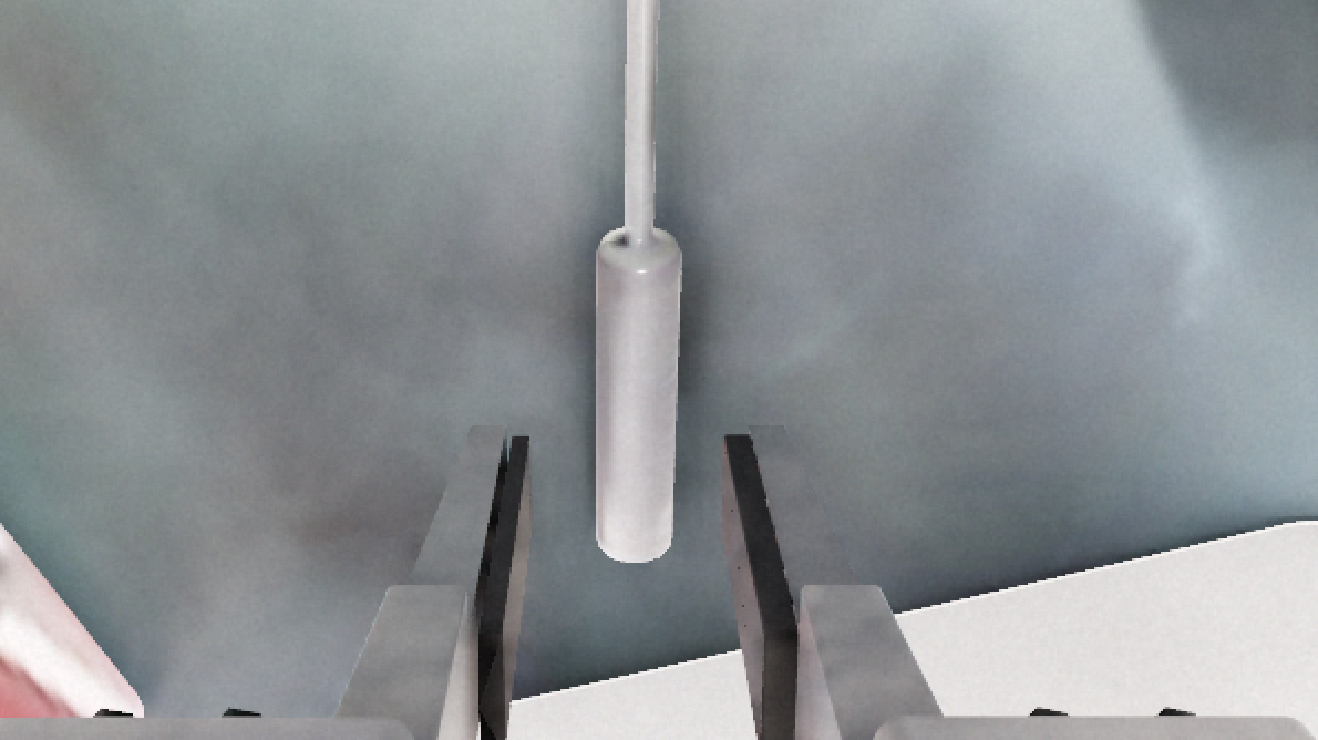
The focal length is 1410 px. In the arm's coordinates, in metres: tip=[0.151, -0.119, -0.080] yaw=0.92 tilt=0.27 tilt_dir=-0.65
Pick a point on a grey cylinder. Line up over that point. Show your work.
Grey cylinder: at (632, 388)
Where the gripper would land: (625, 392)
Offset right in the picture ~ 0.001 m
Offset up in the picture ~ 0.001 m
Picture right, in the arm's axes = (cos(yaw), sin(yaw)) = (cos(0.92), sin(0.92)) = (0.606, 0.796)
Picture up, in the arm's axes = (-sin(yaw), cos(yaw)) = (-0.796, 0.606)
Move = offset right * picture right + offset up * picture up = 0.001 * (0.606, 0.796) + 0.001 * (-0.796, 0.606) = (0.000, 0.001) m
New position = tip + move = (0.151, -0.119) + (0.000, 0.001) = (0.151, -0.118) m
Length of the move = sqrt(0.000**2 + 0.001**2) = 0.001 m
Already lined up (within 0.02 m)? 0.001 < 0.02, so yes
